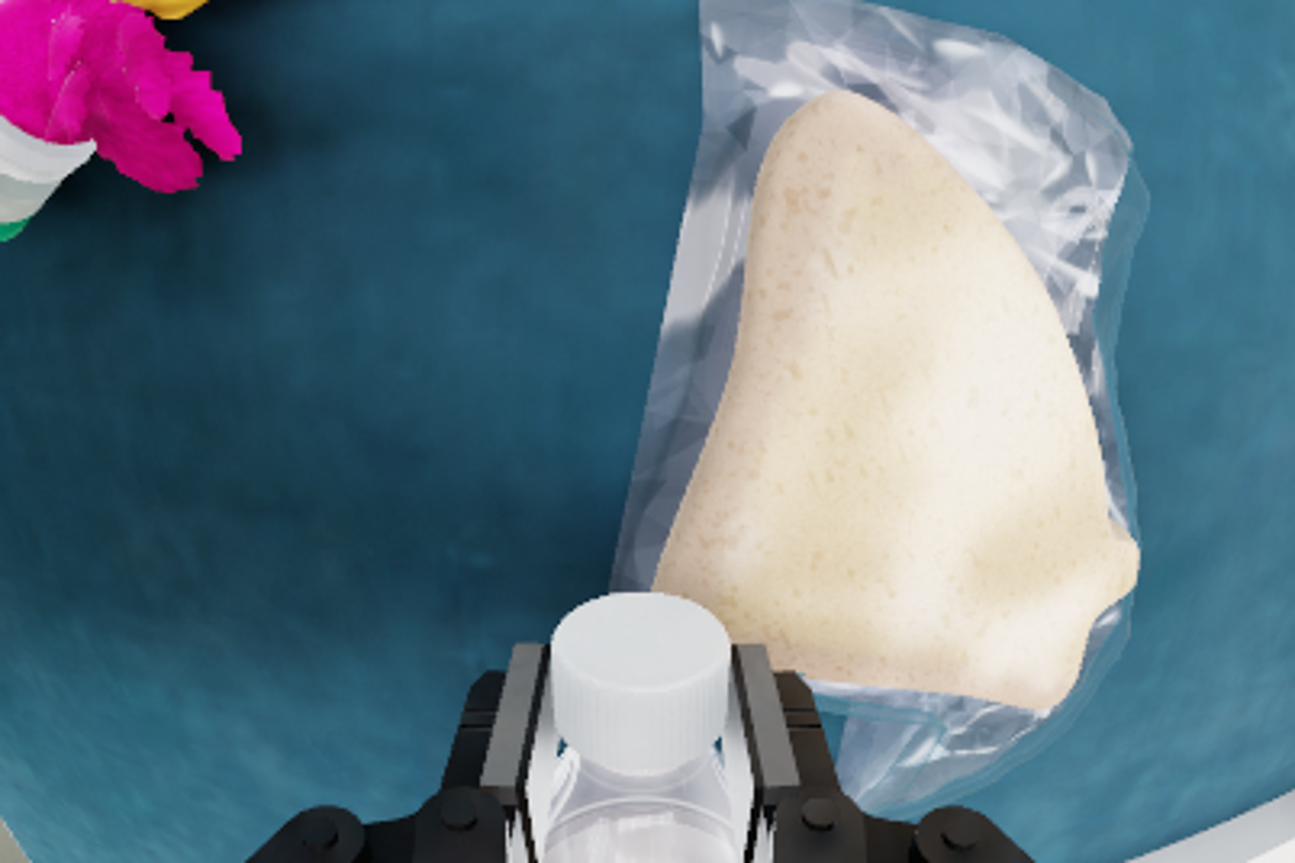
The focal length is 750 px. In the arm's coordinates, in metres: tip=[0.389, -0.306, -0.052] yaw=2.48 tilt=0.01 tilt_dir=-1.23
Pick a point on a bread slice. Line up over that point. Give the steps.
Bread slice: at (968, 600)
Where the gripper would land: (640, 660)
Gap right in the picture ≈ 0.065 m
Gap up in the picture ≈ 0.010 m
Picture right, in the arm's axes = (cos(yaw), sin(yaw)) = (cos(2.48), sin(2.48)) = (-0.789, 0.614)
Picture up, in the arm's axes = (-sin(yaw), cos(yaw)) = (-0.614, -0.789)
Move = gap right · picture right + gap up · picture up = 0.065 · (-0.789, 0.614) + 0.010 · (-0.614, -0.789) = (-0.057, 0.032) m
Goal = tip + move = (0.389, -0.306) + (-0.057, 0.032) = (0.332, -0.274) m
Distance to move = √((-0.057)² + 0.032²) = 0.065 m
Lined up already (within 0.02 m)? 0.065 ≥ 0.02, so no
